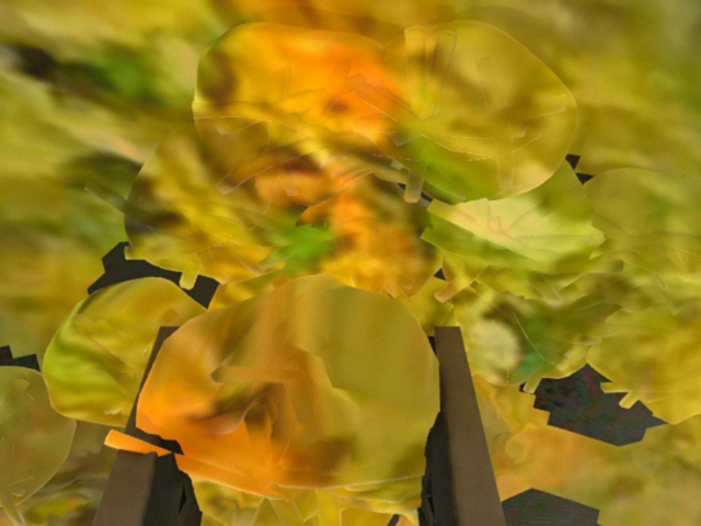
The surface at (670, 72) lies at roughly 14.7 centimetres from the camera.
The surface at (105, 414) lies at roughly 22.1 centimetres from the camera.
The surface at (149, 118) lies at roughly 17.1 centimetres from the camera.
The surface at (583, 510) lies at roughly 26.0 centimetres from the camera.
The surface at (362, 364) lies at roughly 9.6 centimetres from the camera.
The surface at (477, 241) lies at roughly 18.1 centimetres from the camera.
